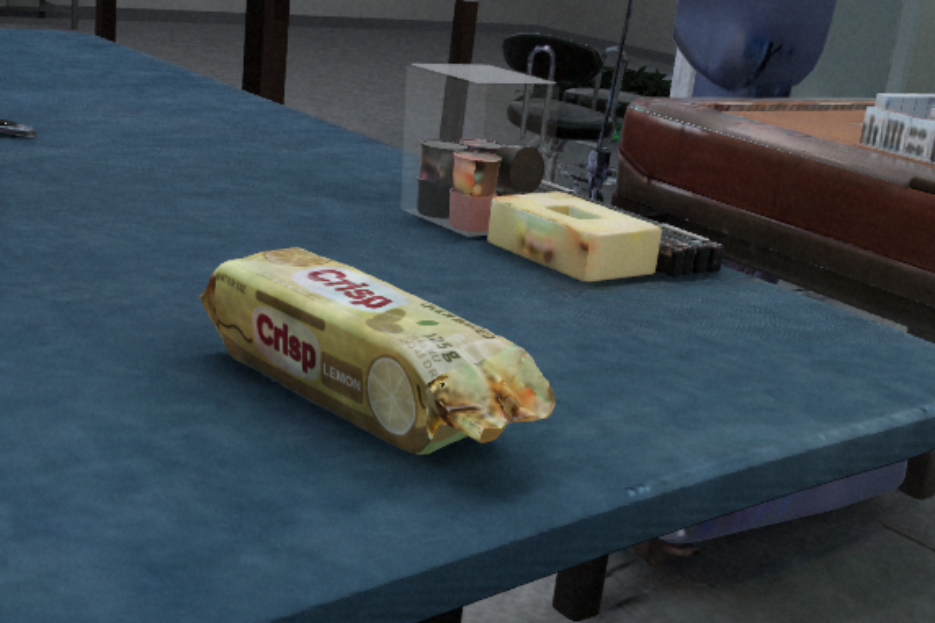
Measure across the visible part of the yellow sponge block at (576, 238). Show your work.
Physical span ≈ 12.6 cm
Edges: (490, 207), (655, 266)
Apparent span = √((655 − 490)² + (266 − 207)²) = 175 px
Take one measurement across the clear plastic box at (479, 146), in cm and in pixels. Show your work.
Physical span ≈ 13.4 cm
Edges: (476, 235), (483, 65)
Apparent span = √((483 − 476)² + (235 − 65)²) = 170 px
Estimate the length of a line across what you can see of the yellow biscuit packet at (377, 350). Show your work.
Physical span ≈ 6.9 cm
Edges: (345, 419), (405, 291)
Apparent span = √((405 − 345)² + (419 − 291)²) = 141 px
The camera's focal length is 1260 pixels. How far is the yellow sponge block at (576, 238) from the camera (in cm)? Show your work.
Distance from the camera = focal length × physical span ÷ apparent span = 1260 × 12.6 ÷ 175 = 90.7 cm
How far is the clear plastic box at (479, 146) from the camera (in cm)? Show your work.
Distance from the camera = focal length × physical span ÷ apparent span = 1260 × 13.4 ÷ 170 = 99.3 cm
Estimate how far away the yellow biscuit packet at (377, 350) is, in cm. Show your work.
Distance from the camera = focal length × physical span ÷ apparent span = 1260 × 6.9 ÷ 141 = 61.7 cm
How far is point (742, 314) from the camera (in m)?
0.830
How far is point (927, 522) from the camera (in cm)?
236.9
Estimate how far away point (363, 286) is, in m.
0.611
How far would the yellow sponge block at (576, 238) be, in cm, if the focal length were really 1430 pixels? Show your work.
Distance from the camera = focal length × physical span ÷ apparent span = 1430 × 12.6 ÷ 175 = 103.0 cm
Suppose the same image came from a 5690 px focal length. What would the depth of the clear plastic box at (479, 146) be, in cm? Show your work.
Distance from the camera = focal length × physical span ÷ apparent span = 5690 × 13.4 ÷ 170 = 448.5 cm
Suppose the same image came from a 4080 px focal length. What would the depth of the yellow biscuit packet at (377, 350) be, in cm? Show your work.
Distance from the camera = focal length × physical span ÷ apparent span = 4080 × 6.9 ÷ 141 = 199.7 cm
